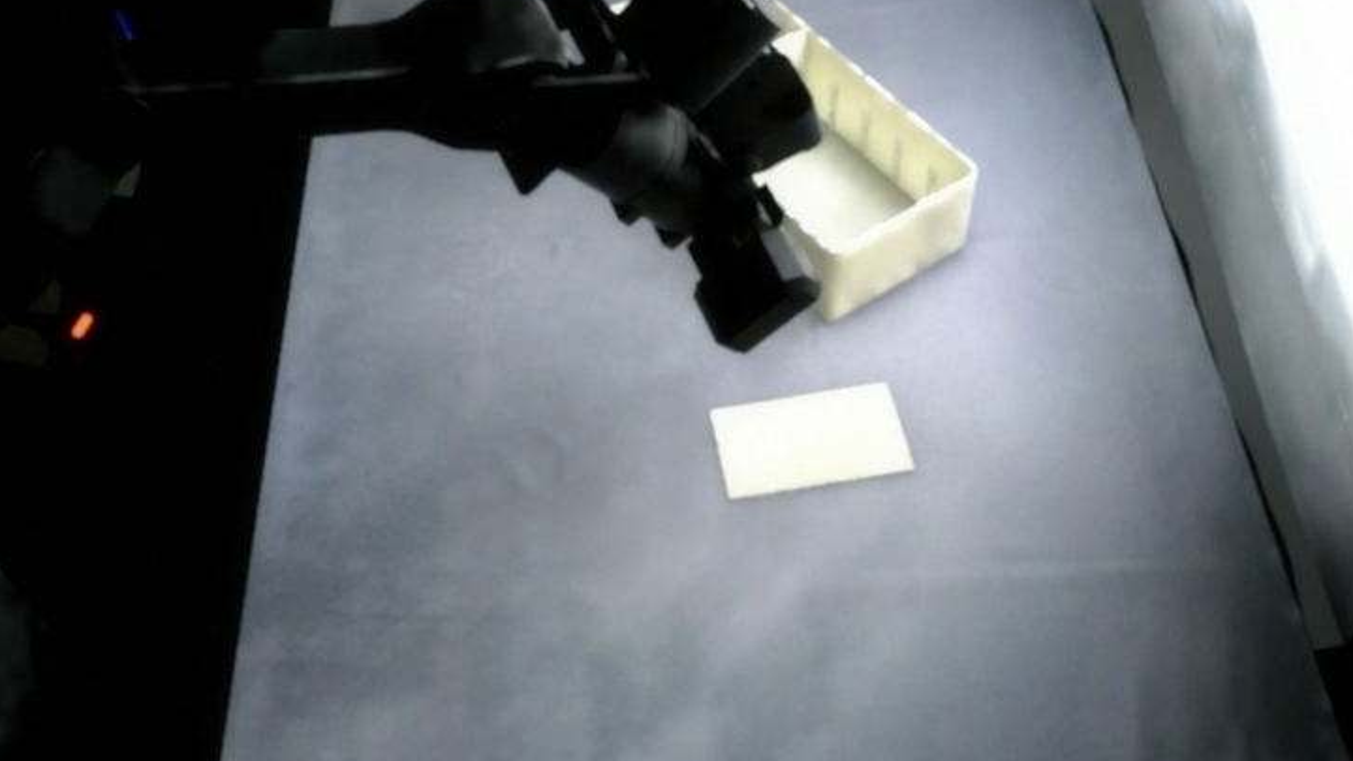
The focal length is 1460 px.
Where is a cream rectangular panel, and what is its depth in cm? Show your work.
Position in the image: (852, 442)
Edge pixels: (719, 455), (899, 426)
Apparent size = sqrt((899 - 719)^2 + (455 - 426)^2) = 182 px
True size: about 11.2 cm
Distance = focal length * true size / apparent size = 1460 * 11.2 / 182 = 89.8 cm
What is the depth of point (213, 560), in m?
1.52
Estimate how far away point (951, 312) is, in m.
0.95
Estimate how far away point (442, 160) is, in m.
1.09
